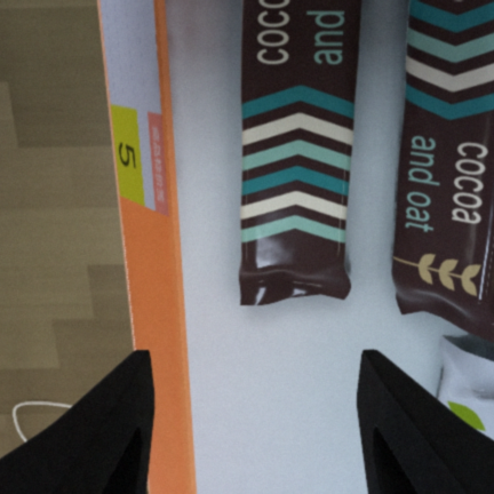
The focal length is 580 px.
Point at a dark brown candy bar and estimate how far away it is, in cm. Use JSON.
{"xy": [283, 108], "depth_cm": 16.8}
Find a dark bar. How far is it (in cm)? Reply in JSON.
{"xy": [477, 134], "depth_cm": 16.1}
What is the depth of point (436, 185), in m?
0.175
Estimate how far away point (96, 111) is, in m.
1.092
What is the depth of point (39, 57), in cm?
105.7
